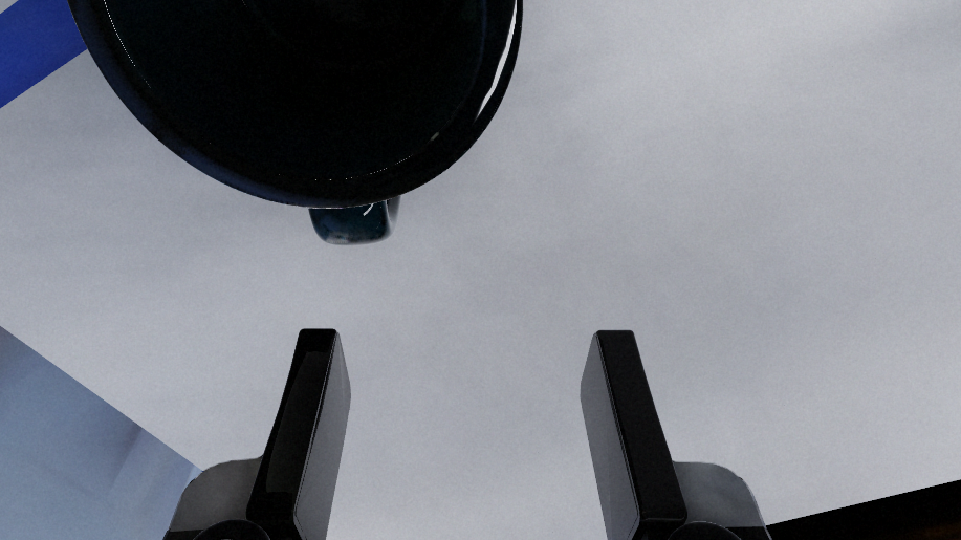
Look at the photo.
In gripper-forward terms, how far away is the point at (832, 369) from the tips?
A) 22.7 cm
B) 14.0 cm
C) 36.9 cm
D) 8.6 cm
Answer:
B
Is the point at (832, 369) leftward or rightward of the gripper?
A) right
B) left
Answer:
A
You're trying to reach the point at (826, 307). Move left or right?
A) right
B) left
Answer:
A
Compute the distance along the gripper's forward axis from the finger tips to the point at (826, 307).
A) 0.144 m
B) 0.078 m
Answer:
A
